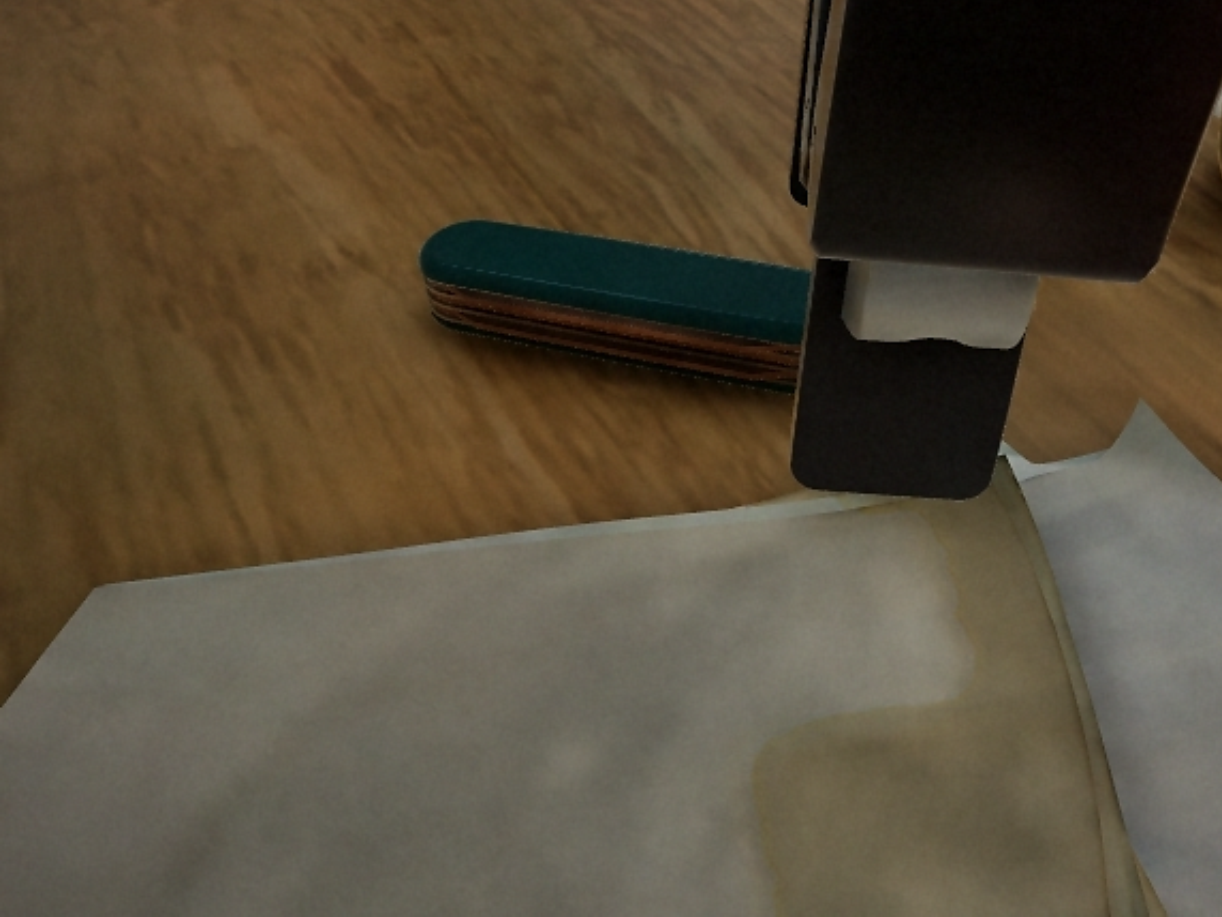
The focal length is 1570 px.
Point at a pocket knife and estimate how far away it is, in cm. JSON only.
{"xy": [667, 332], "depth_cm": 27.9}
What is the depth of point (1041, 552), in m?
0.226
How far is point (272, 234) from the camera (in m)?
0.347
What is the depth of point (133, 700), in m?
0.227
